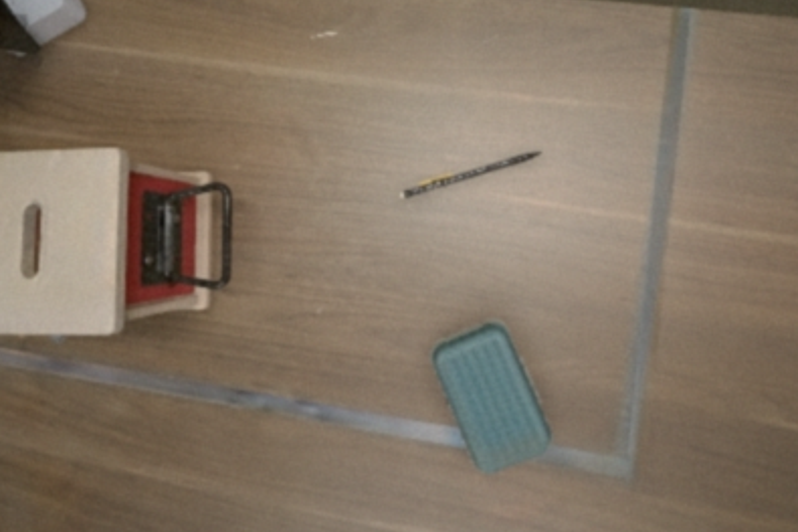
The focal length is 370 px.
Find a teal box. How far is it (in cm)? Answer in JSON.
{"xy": [489, 371], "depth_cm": 32.6}
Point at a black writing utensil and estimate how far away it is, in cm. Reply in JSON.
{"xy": [514, 160], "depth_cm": 37.5}
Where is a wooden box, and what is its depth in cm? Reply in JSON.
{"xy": [51, 179], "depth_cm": 30.2}
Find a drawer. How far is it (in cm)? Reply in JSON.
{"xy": [156, 274], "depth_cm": 34.4}
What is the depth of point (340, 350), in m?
0.387
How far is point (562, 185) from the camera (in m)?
0.377
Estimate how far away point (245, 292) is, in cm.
39.9
